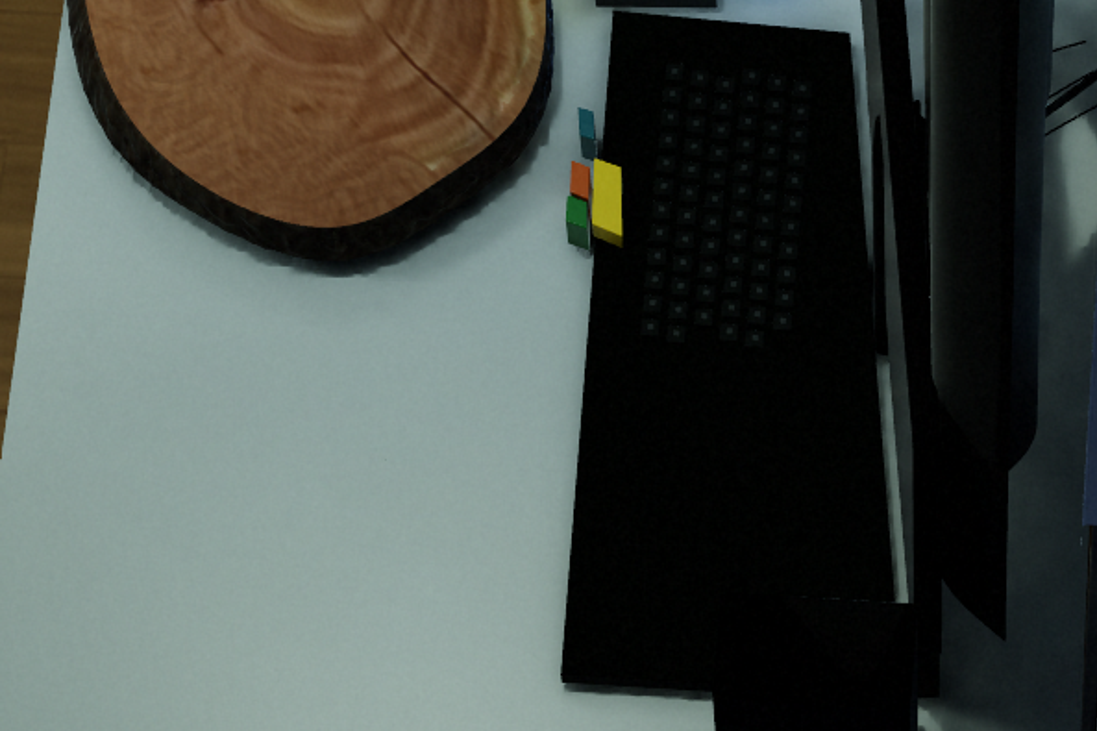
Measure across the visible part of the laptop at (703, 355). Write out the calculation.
Physical size ≈ 20.4 cm
Edge pixels: (586, 346), (876, 369)
Size in pixels = sqrt((876 - 586)^2 + (369 - 346)^2) = 291 px
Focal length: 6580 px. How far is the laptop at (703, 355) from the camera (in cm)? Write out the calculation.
Depth = focal length * physical size / size in pixels = 6580 * 20.4 / 291 = 461.3 cm
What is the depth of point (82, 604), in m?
4.540
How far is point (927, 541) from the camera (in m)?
4.276
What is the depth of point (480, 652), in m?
4.523
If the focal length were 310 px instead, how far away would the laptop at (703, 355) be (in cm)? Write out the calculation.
Depth = focal length * physical size / size in pixels = 310 * 20.4 / 291 = 21.7 cm
